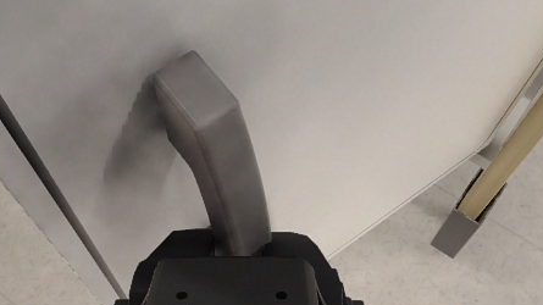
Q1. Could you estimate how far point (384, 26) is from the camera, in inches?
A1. 7.6 in

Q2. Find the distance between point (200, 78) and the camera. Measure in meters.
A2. 0.133 m

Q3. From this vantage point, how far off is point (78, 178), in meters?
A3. 0.148 m

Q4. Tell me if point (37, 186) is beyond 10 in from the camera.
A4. no

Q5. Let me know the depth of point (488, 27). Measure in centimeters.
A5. 25.4 cm

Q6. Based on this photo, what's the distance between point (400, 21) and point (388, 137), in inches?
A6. 3.6 in

